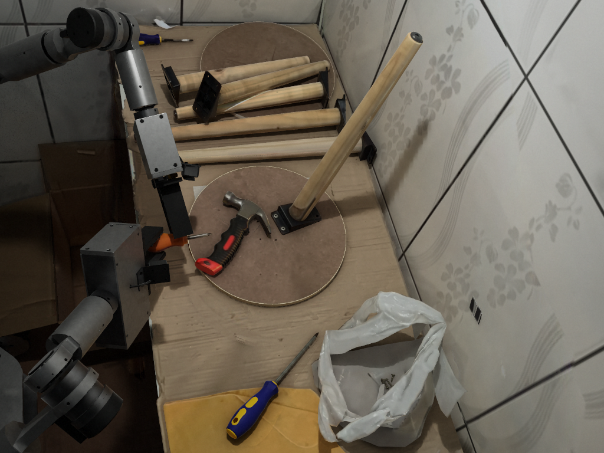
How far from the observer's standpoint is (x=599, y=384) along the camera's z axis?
660 millimetres

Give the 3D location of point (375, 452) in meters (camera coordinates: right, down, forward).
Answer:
(0.112, 0.345, 0.897)

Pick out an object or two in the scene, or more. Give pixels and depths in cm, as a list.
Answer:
- white plastic bag (377, 425): 78.3 cm
- pale wooden leg (269, 153): 112.4 cm

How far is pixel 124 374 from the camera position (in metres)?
1.70

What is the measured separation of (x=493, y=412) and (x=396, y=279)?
28.6cm

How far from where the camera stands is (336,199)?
1.13m

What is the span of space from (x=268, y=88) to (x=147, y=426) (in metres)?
1.02

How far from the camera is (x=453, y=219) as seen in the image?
36.21 inches

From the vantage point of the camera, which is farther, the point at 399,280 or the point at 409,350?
the point at 399,280

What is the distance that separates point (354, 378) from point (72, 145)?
1028 mm

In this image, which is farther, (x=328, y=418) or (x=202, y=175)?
(x=202, y=175)

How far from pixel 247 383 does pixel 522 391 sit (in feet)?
1.32

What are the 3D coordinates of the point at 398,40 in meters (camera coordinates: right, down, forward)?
(0.170, -0.326, 1.033)

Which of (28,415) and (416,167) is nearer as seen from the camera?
(416,167)

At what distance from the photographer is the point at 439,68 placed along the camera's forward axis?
0.91m

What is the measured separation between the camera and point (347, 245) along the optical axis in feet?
3.54

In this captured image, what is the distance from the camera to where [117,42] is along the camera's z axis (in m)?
0.81

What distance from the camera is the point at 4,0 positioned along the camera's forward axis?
116.2 cm
